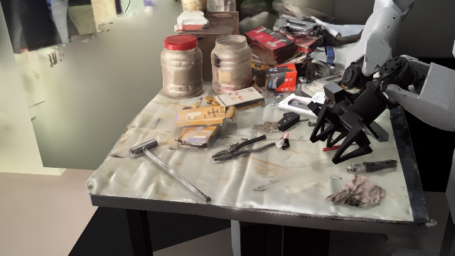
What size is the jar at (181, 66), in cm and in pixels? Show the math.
True size ≈ 18.0 cm
Edge pixels: (181, 49), (183, 97)
Size in the image = √((183 - 181)² + (97 - 49)²) = 48 px
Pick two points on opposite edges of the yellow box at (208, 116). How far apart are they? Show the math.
True size ≈ 21.3 cm
Edge pixels: (174, 120), (238, 113)
Size in the image = √((238 - 174)² + (120 - 113)²) = 64 px
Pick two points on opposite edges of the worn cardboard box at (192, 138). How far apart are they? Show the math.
True size ≈ 12.5 cm
Edge pixels: (175, 140), (214, 137)
Size in the image = √((214 - 175)² + (140 - 137)²) = 39 px
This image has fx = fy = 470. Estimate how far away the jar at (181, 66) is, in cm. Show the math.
Distance = focal length · true size / size in the image = 470 · 18.0 / 48 = 176.2 cm
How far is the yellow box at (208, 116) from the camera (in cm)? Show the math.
Distance = focal length · true size / size in the image = 470 · 21.3 / 64 = 156.4 cm
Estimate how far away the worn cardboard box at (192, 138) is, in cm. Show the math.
Distance = focal length · true size / size in the image = 470 · 12.5 / 39 = 150.6 cm
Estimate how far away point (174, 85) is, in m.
1.787
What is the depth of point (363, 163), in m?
1.323
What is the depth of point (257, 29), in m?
1.975
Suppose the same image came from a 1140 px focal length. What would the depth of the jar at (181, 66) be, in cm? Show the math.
Distance = focal length · true size / size in the image = 1140 · 18.0 / 48 = 427.5 cm
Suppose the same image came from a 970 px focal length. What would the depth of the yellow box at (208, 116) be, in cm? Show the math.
Distance = focal length · true size / size in the image = 970 · 21.3 / 64 = 322.8 cm
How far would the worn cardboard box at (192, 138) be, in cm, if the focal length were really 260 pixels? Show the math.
Distance = focal length · true size / size in the image = 260 · 12.5 / 39 = 83.3 cm
